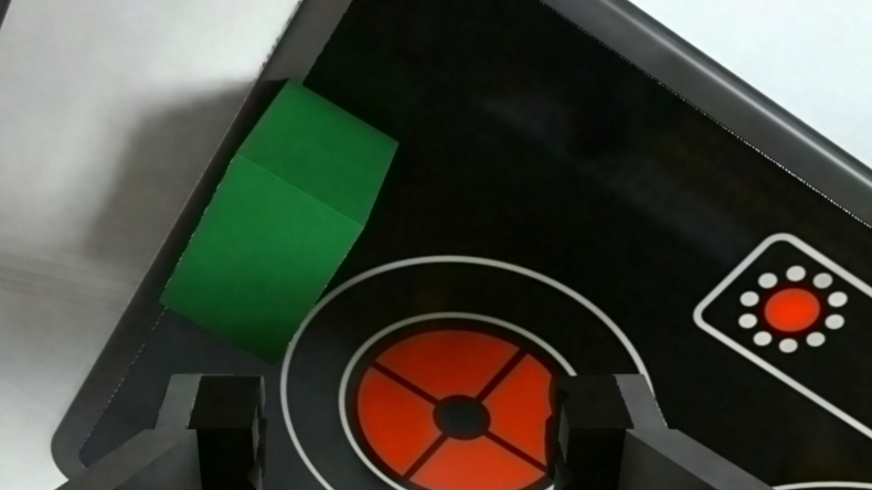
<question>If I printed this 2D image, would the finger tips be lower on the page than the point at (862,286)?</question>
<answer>yes</answer>
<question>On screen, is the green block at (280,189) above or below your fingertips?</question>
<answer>above</answer>
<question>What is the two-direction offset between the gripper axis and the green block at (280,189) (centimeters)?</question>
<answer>2.2 cm to the left, 2.7 cm up</answer>
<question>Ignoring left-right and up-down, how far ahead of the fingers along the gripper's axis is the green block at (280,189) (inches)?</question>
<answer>approx. 1.1 in</answer>
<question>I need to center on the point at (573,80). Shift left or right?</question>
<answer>right</answer>
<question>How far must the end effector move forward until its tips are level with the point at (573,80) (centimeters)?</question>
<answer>approx. 5.3 cm</answer>
